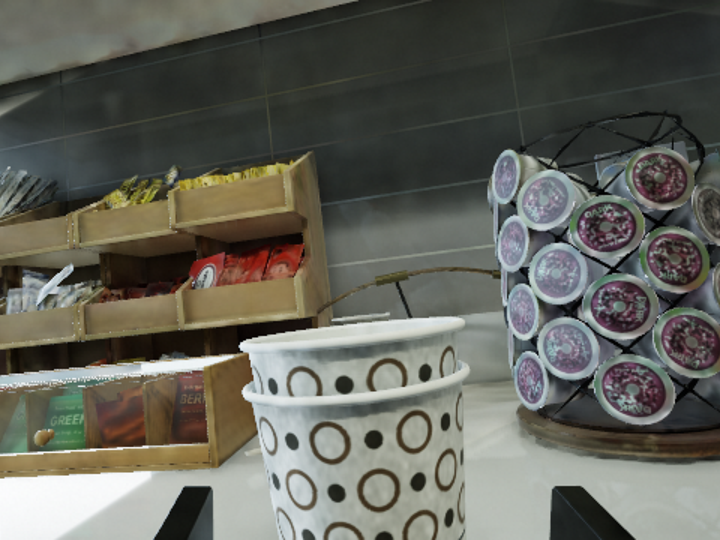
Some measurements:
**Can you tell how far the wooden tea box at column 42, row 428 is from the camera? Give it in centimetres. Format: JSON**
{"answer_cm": 44.7}

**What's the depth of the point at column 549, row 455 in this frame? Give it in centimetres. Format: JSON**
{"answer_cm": 38.4}

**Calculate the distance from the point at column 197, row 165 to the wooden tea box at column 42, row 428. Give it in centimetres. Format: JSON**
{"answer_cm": 48.8}

